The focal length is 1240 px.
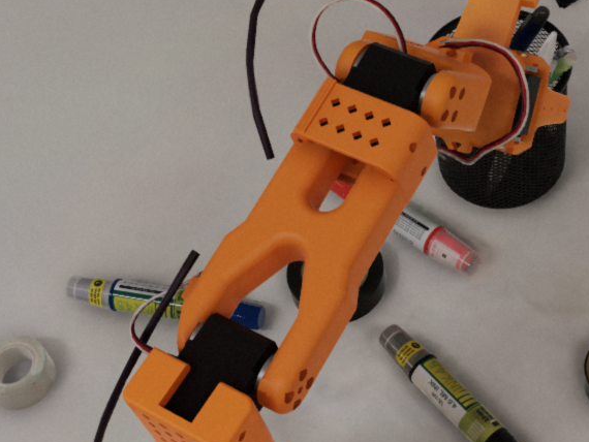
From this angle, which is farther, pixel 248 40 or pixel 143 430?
pixel 143 430

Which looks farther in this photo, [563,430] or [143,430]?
[143,430]

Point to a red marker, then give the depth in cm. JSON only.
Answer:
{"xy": [414, 232], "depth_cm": 78.4}

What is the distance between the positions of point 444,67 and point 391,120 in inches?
2.17

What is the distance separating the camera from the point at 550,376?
72.9cm

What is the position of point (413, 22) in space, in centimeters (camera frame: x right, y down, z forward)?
(8.9, -14.8, 91.8)

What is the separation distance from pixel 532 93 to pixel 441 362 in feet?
0.716

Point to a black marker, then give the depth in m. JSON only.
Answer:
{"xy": [478, 415], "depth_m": 0.700}

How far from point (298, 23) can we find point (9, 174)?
0.239 meters

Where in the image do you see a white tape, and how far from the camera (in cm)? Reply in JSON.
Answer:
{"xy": [1, 397], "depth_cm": 76.3}

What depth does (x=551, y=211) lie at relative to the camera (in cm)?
79.8

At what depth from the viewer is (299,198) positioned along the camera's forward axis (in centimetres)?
50.8

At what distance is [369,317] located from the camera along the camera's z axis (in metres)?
0.774

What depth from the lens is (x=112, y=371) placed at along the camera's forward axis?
783 mm

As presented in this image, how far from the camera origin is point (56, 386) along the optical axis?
78.3 cm

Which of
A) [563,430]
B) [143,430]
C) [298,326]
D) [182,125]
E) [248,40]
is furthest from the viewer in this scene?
[182,125]

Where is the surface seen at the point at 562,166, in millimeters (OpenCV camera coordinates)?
(176, -36, 806)

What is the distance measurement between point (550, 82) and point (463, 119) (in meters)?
0.217

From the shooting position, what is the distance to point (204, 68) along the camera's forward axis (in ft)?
3.032

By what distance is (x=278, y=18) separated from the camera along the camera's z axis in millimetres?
943
